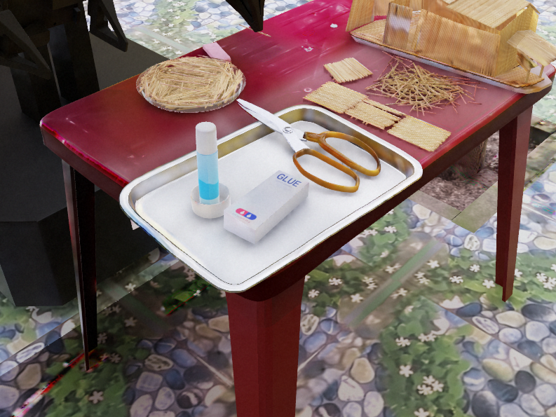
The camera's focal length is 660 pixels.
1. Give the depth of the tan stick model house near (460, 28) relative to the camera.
About 0.971 m from the camera.
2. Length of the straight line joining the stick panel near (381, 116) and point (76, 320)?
approx 0.739 m
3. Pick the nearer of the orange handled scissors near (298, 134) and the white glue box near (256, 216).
Looks like the white glue box.
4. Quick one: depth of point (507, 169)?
Point (507, 169) sits about 1.176 m away.
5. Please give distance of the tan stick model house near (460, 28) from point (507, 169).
0.316 m or so.
